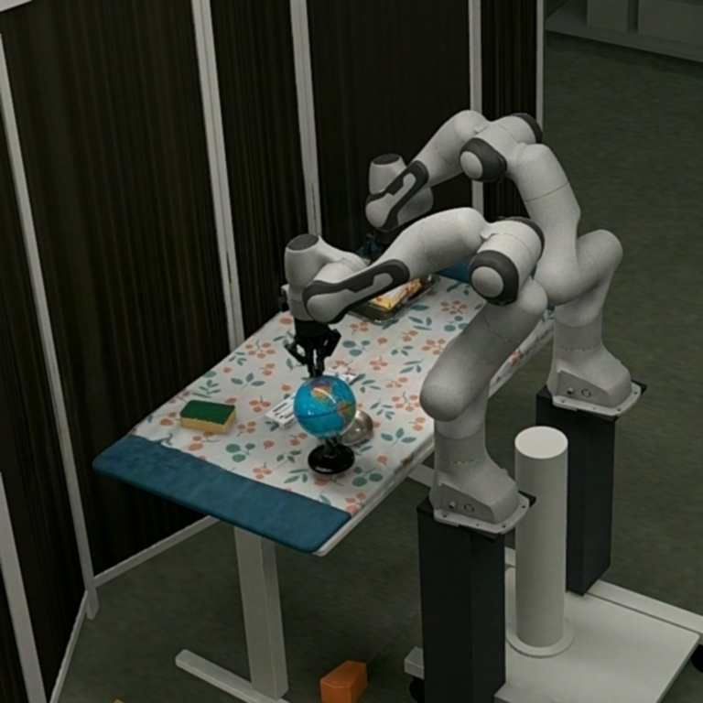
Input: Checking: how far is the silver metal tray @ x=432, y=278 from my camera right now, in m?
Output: It's about 4.92 meters away.
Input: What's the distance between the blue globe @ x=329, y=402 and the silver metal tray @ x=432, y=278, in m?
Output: Estimated: 0.89 meters.
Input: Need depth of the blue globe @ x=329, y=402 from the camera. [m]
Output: It's roughly 4.13 meters from the lens.
